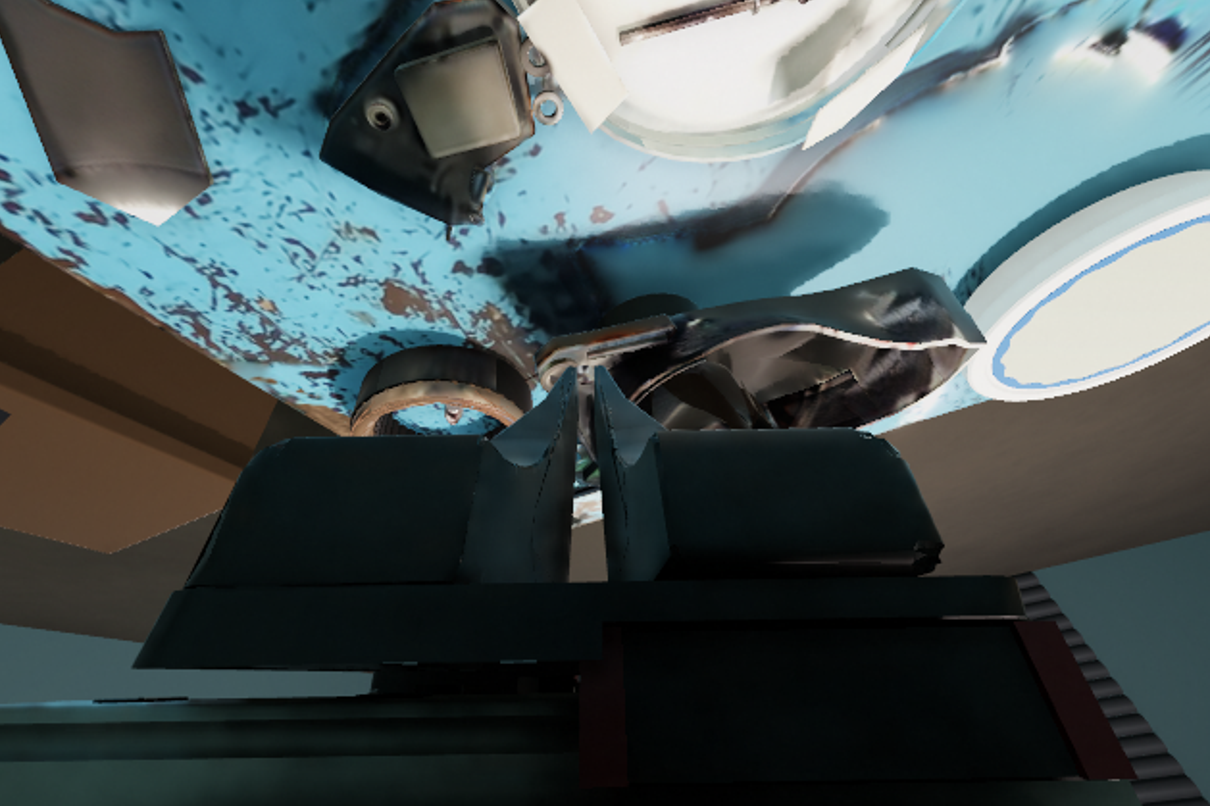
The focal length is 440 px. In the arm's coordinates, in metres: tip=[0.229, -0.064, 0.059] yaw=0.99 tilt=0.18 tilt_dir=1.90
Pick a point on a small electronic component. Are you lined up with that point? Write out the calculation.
Small electronic component: pixel (476, 87)
Going straight down, the gripper lands at: (563, 220)
Gap right in the picture ≈ -0.026 m
Gap up in the picture ≈ 0.062 m
Picture right, in the arm's axes = (cos(yaw), sin(yaw)) = (cos(0.99), sin(0.99)) = (0.549, 0.836)
Picture up, in the arm's axes = (-sin(yaw), cos(yaw)) = (-0.836, 0.549)
Move = gap right × picture right + gap up × picture up = -0.026 × (0.549, 0.836) + 0.062 × (-0.836, 0.549) = (-0.066, 0.012) m
New position = tip + move = (0.229, -0.064) + (-0.066, 0.012) = (0.163, -0.052) m
Distance to move = √((-0.066)² + 0.012²) = 0.067 m
Lined up (within 0.02 m)? 0.067 ≥ 0.02, so no
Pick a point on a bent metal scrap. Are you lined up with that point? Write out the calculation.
Bent metal scrap: pixel (131, 81)
Going straight down, the gripper lands at: (563, 220)
Gap right in the picture ≈ -0.141 m
Gap up in the picture ≈ 0.064 m
Picture right, in the arm's axes = (cos(yaw), sin(yaw)) = (cos(0.99), sin(0.99)) = (0.549, 0.836)
Picture up, in the arm's axes = (-sin(yaw), cos(yaw)) = (-0.836, 0.549)
Move = gap right × picture right + gap up × picture up = -0.141 × (0.549, 0.836) + 0.064 × (-0.836, 0.549) = (-0.131, -0.083) m
New position = tip + move = (0.229, -0.064) + (-0.131, -0.083) = (0.098, -0.147) m
Distance to move = √((-0.131)² + (-0.083)²) = 0.155 m
Lined up (within 0.02 m)? 0.155 ≥ 0.02, so no
